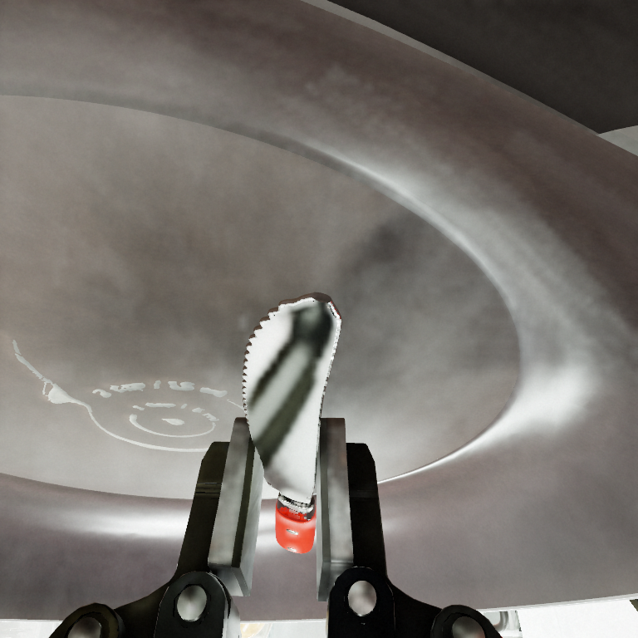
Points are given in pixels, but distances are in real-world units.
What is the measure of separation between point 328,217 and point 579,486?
13.6cm

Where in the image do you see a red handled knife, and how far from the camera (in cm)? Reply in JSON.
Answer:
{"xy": [288, 385], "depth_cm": 7.6}

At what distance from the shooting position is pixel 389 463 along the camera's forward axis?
0.657 ft

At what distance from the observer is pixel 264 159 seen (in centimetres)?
7.5

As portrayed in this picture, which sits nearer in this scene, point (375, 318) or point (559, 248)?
point (559, 248)

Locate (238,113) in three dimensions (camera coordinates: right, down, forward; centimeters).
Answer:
(-1.2, -3.0, 6.8)

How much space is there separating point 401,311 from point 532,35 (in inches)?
3.12

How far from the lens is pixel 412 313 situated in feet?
0.361

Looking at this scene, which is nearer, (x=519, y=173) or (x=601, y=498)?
(x=519, y=173)

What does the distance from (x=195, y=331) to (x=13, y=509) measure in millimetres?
183

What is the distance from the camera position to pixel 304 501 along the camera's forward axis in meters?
0.144

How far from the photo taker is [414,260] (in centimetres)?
9.5

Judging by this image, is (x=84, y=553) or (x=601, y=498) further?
(x=84, y=553)

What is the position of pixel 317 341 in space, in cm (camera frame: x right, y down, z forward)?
(0.0, 0.3, 6.1)

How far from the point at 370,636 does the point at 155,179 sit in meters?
0.088

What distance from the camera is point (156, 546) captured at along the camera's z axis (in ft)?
0.832

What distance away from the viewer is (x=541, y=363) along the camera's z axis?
12.8cm

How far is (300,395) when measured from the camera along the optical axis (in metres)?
0.078
